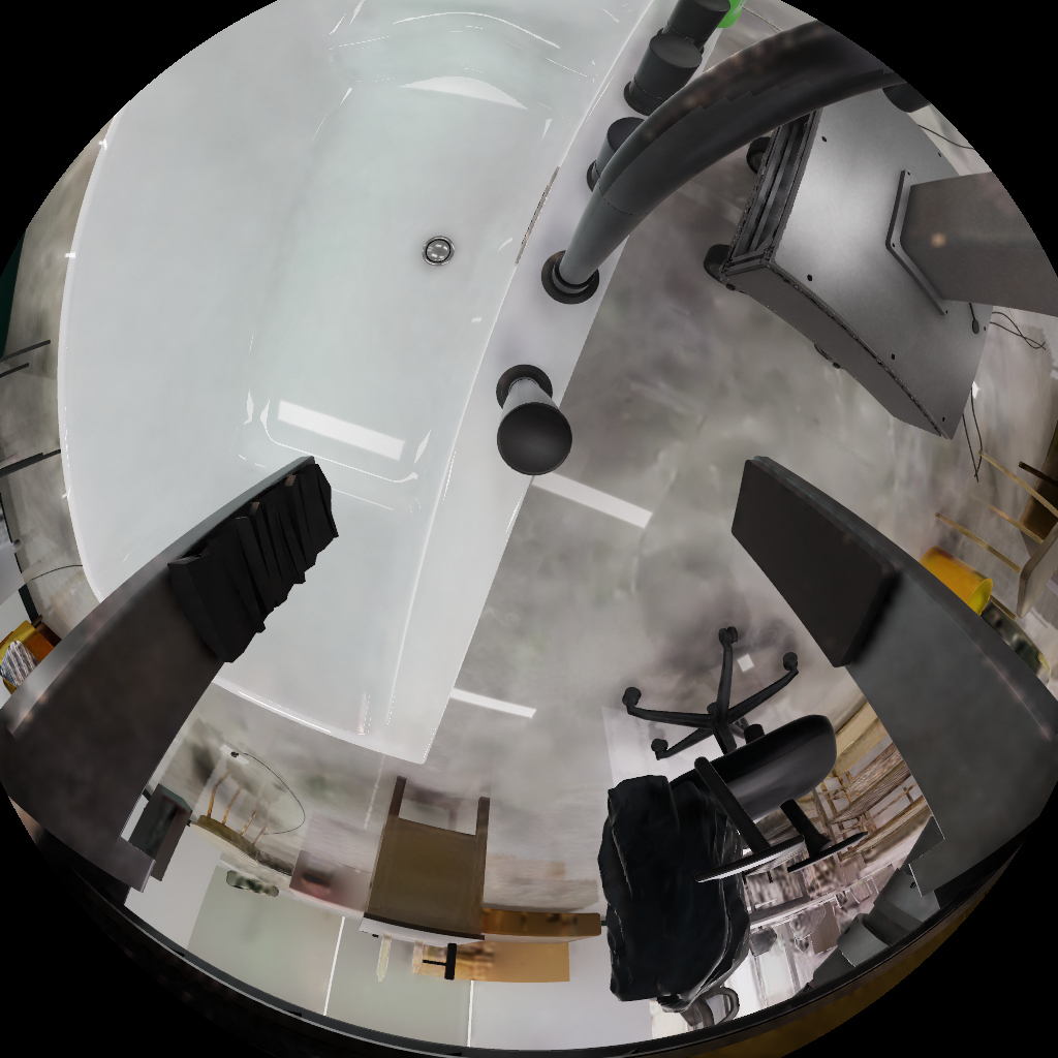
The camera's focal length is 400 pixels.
(1) Does the width of the hand shower exceed 1 cm? Yes or no?
Solution: yes
